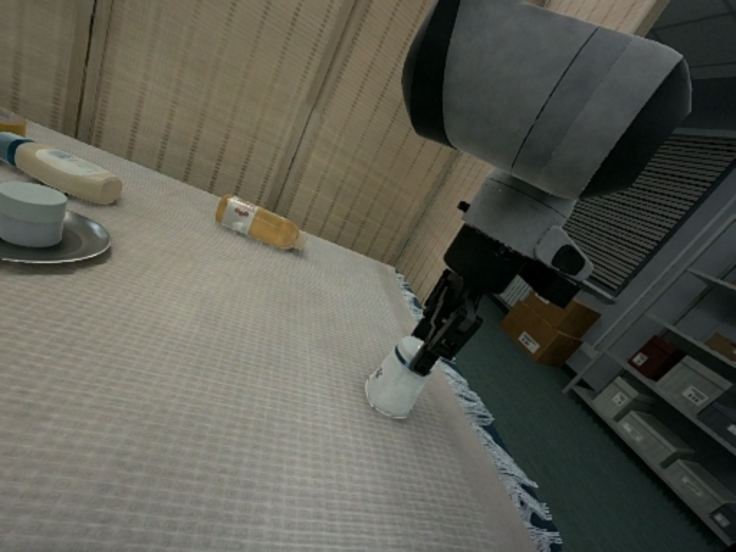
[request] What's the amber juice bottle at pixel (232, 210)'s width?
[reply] I'd say 6.2 centimeters.
